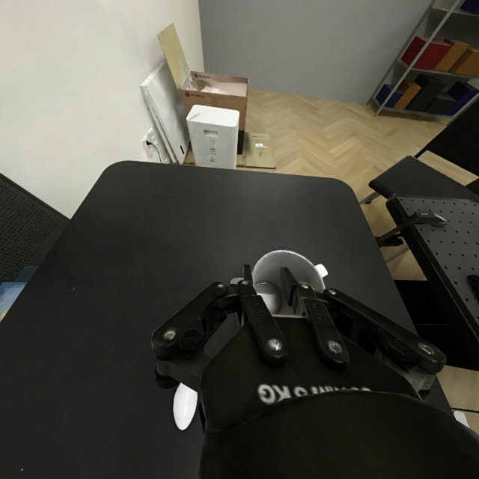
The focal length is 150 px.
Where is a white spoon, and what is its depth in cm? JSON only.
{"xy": [185, 411], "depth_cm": 20.1}
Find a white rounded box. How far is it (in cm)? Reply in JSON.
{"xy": [219, 128], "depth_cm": 105.7}
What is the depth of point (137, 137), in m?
1.08
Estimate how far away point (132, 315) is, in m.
0.26
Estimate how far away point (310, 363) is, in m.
0.06
